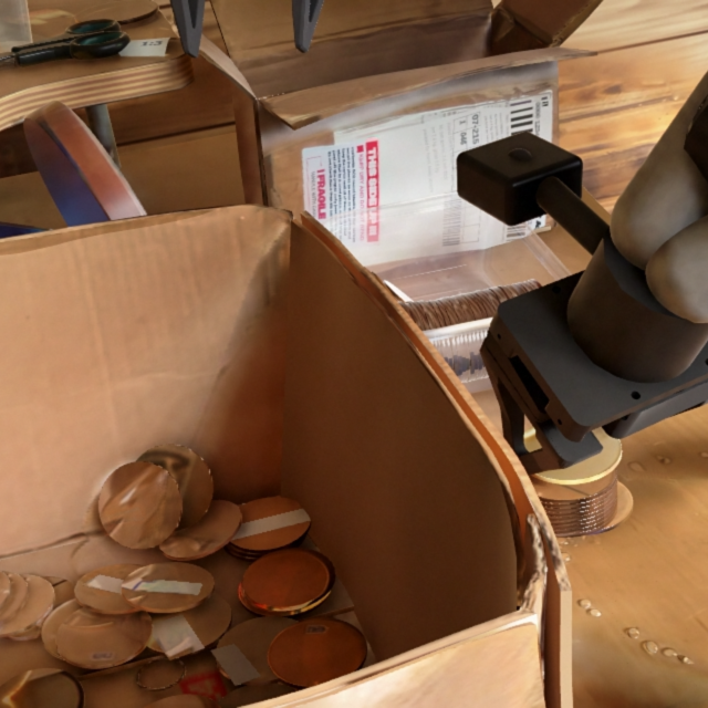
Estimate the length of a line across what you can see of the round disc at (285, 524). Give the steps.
True span ~ 4.0 cm
Opposite edges: (241, 524), (310, 524)
Span in the image = 310 - 241 = 69 px
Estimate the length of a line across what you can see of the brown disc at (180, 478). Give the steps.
True span ~ 4.8 cm
Opposite edges: (161, 444), (202, 517)
Span in the image = sqrt((202 - 161)**2 + (517 - 444)**2) = 84 px
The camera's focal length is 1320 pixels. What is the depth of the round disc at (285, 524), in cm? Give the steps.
Distance from the camera = focal length * true span / span in the image = 1320 * 4.0 / 69 = 76.5 cm
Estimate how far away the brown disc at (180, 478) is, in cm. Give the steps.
Distance from the camera = focal length * true span / span in the image = 1320 * 4.8 / 84 = 75.4 cm
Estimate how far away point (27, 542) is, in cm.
76.5
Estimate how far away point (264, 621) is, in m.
0.682
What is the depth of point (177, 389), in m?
0.751
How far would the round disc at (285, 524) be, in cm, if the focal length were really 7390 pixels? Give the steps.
Distance from the camera = focal length * true span / span in the image = 7390 * 4.0 / 69 = 428.4 cm
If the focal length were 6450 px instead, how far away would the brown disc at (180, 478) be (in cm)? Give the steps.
Distance from the camera = focal length * true span / span in the image = 6450 * 4.8 / 84 = 368.6 cm
